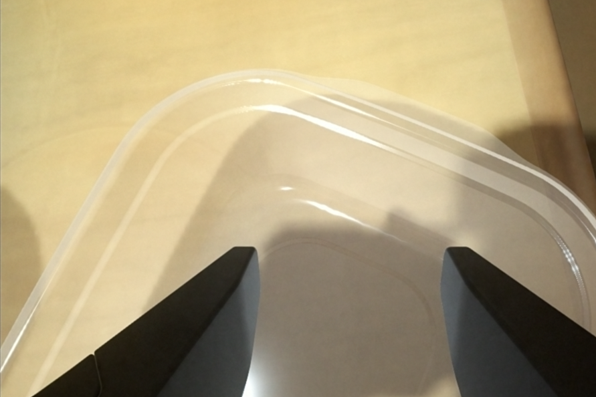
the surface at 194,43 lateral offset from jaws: 6 cm left.
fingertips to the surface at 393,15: 14 cm.
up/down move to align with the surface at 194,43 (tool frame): 2 cm up.
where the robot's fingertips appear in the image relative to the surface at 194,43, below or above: Below.
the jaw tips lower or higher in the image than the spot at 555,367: Higher.
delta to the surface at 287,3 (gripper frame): 2 cm left, 4 cm up, 14 cm forward.
